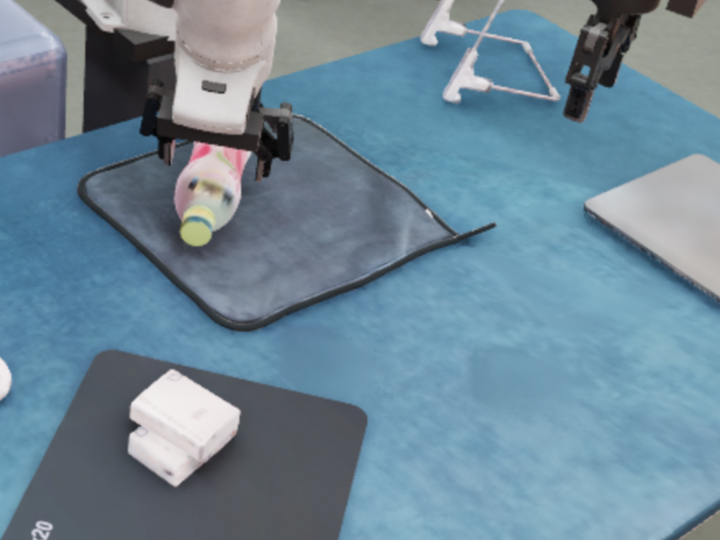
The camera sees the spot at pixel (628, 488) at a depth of 3.7 ft.
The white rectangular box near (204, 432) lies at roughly 3.4 ft from the camera.
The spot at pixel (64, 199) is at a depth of 4.3 ft.
